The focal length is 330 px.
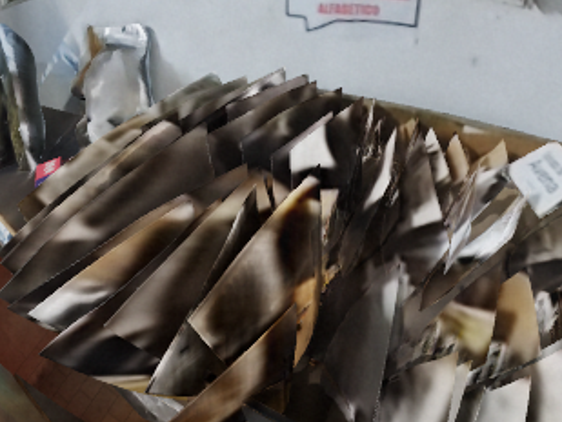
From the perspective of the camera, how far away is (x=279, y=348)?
0.108m

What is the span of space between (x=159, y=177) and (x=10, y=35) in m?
0.369

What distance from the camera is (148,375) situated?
12.5 centimetres

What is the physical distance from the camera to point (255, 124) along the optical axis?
210 mm

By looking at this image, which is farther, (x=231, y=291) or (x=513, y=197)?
(x=513, y=197)

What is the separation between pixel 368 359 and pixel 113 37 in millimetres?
485

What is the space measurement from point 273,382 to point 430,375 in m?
0.059

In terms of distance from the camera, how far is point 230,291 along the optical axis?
0.344 feet

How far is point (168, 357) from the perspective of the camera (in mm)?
85

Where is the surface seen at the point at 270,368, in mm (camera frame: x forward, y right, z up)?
(110, -6, -55)

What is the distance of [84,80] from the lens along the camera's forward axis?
378 mm

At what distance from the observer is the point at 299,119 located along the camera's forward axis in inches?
7.94

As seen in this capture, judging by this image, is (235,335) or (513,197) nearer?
(235,335)

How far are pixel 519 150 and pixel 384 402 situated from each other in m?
0.251

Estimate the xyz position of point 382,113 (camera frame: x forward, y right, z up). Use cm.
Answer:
(28.4, 9.2, 8.9)

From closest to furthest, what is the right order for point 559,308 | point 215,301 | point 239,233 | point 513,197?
1. point 215,301
2. point 239,233
3. point 559,308
4. point 513,197

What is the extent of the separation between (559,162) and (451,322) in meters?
0.121

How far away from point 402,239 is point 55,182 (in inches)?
8.22

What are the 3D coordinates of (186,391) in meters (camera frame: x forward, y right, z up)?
(0.098, -0.034, -0.060)

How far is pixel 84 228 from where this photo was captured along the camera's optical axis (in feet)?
0.419

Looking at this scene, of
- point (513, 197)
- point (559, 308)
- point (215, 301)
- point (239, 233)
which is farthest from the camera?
point (513, 197)

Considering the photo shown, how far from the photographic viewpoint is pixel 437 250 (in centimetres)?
15.1

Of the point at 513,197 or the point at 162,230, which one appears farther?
the point at 513,197
